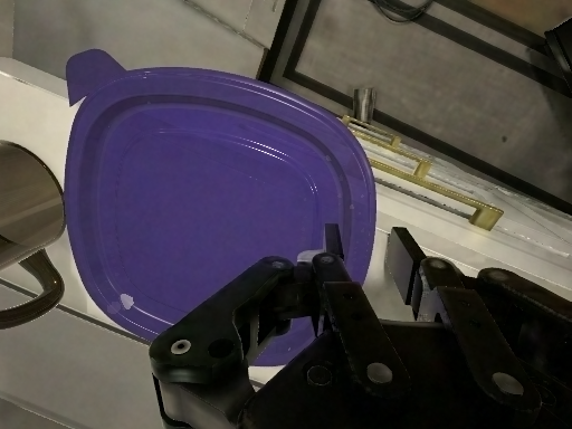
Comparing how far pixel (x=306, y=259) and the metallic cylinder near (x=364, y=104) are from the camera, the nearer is pixel (x=306, y=259).
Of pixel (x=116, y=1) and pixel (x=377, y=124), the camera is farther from pixel (x=377, y=124).
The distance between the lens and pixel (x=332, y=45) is 38.3 inches.
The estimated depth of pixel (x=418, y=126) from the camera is 39.9 inches.
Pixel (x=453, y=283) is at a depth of 4.3 inches.
